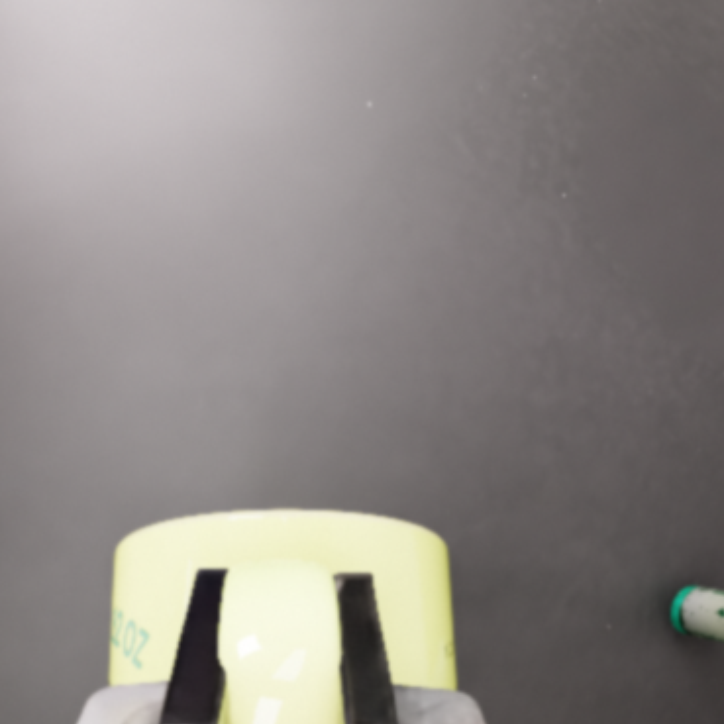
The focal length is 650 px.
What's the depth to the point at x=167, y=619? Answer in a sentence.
Looking through the camera, the point at x=167, y=619 is about 119 mm away.
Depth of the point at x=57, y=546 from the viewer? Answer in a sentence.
The point at x=57, y=546 has a depth from the camera of 221 mm.
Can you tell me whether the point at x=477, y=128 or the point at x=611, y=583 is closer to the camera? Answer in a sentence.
In this photo, of the point at x=477, y=128 and the point at x=611, y=583, the one closer to the camera is the point at x=611, y=583.
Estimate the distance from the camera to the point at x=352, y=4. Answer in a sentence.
Relative to the camera, the point at x=352, y=4 sits at a depth of 289 mm.
